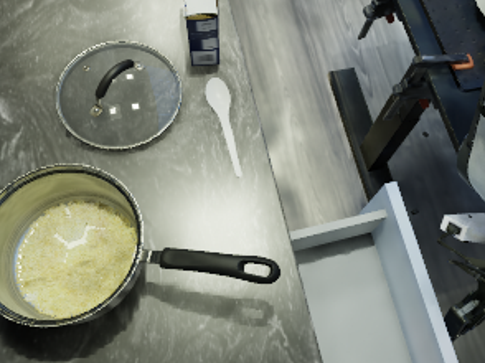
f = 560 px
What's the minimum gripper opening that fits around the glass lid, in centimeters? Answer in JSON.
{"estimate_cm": 16.9}

